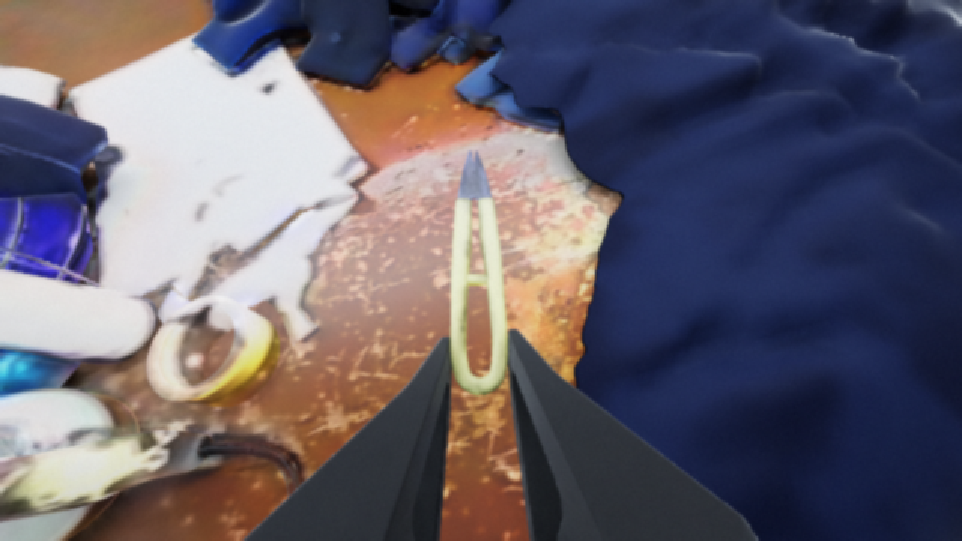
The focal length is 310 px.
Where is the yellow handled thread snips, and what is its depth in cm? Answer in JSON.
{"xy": [474, 385], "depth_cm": 10.0}
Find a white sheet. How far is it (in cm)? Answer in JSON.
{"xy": [203, 185], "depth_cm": 32.4}
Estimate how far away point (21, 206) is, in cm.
26.5
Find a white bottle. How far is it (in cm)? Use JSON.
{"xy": [68, 328], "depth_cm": 22.9}
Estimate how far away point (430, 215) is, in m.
0.296
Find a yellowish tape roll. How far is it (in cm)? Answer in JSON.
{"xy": [182, 346], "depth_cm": 24.9}
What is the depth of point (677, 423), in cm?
18.3
